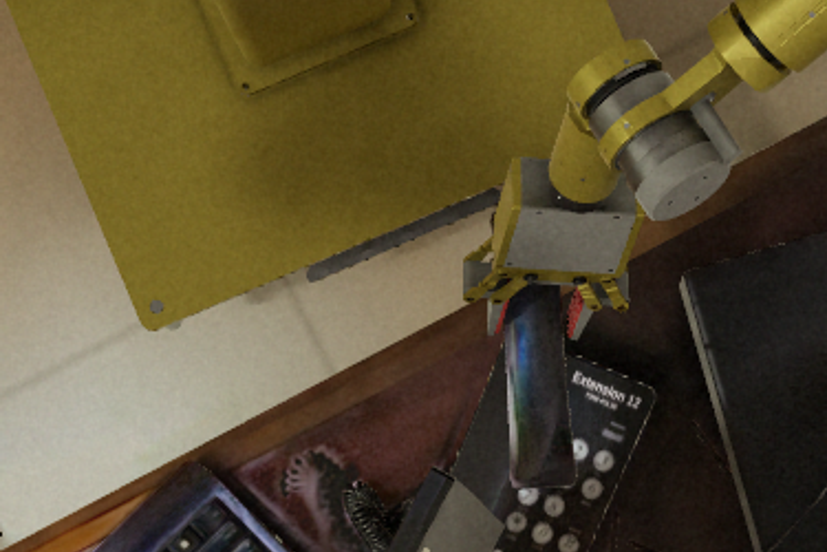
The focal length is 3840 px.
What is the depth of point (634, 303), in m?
2.983
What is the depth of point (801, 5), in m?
2.408
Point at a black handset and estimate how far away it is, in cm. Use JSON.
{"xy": [532, 308], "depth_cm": 279.3}
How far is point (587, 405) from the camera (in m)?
2.929
